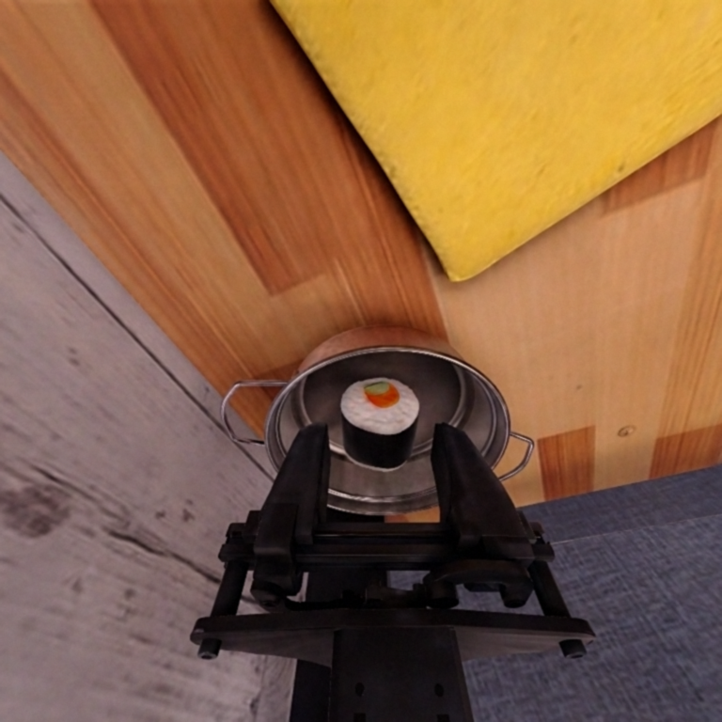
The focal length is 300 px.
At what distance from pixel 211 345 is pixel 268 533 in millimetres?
83

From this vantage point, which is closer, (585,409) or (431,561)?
(431,561)

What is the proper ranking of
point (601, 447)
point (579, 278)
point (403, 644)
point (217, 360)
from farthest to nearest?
point (601, 447) > point (217, 360) > point (579, 278) > point (403, 644)

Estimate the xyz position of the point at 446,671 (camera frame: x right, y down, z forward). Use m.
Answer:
(0.018, 0.067, 0.064)

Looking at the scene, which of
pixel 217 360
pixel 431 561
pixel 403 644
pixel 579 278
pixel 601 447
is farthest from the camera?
pixel 601 447

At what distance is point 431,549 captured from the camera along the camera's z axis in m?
0.090

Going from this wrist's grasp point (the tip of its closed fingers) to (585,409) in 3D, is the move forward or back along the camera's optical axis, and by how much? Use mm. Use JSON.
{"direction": "forward", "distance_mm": 22}

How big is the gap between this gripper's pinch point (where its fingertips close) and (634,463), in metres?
0.162

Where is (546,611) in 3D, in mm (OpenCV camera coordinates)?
(51, 68, 81)

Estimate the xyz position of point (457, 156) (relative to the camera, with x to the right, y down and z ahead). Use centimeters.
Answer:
(2.8, -5.9, 8.5)

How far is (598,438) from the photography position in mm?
165

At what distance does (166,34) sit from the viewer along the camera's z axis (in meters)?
0.078

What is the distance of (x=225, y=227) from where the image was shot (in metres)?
0.104

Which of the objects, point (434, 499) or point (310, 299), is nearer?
point (310, 299)

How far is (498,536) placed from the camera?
8.5 centimetres

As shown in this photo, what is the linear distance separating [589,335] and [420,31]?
12.2 cm

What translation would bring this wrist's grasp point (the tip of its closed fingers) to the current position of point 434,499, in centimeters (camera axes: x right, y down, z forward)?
(2.8, 3.3, 1.6)

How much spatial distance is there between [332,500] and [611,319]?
0.149 metres

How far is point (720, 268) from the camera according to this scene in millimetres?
112

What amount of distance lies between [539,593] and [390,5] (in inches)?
6.14

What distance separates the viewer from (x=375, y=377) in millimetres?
139

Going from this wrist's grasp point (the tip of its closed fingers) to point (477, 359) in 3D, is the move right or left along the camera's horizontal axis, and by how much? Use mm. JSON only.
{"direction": "right", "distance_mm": 44}

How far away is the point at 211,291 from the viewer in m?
0.118

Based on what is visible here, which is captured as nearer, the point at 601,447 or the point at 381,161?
the point at 381,161

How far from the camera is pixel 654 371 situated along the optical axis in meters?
0.139

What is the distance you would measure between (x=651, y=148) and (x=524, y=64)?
0.147 ft
